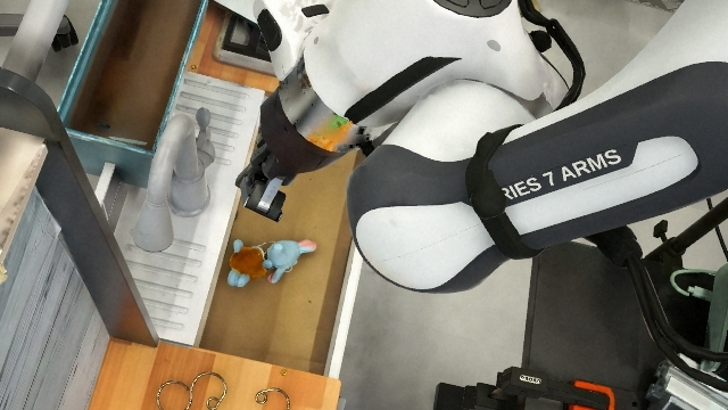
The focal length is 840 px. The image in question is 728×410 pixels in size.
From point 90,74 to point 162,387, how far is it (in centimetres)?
32.6

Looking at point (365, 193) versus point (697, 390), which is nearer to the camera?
point (365, 193)

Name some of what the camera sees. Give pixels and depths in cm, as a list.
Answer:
- tap lever (201,142): 91.7 cm
- faucet (159,239): 78.4 cm

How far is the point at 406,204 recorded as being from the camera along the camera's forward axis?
0.463 meters

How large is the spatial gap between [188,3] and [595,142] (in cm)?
66.1

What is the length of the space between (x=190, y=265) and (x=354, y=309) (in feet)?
2.131

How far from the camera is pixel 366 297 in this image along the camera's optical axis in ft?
5.102

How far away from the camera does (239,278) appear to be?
1.005 m

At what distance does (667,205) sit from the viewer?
1.282ft

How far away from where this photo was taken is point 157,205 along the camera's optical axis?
0.758 meters

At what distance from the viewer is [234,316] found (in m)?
1.022

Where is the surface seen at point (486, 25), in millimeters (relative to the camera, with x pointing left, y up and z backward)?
(-70, 102, -481)

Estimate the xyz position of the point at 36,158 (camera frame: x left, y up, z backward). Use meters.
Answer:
(0.176, 0.025, -0.453)

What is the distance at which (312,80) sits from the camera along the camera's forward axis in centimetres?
56.4

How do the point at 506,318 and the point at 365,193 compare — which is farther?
the point at 506,318

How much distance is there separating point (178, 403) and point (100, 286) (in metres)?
0.207

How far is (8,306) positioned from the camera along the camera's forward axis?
20.63 inches

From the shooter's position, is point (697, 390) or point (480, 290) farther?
point (480, 290)
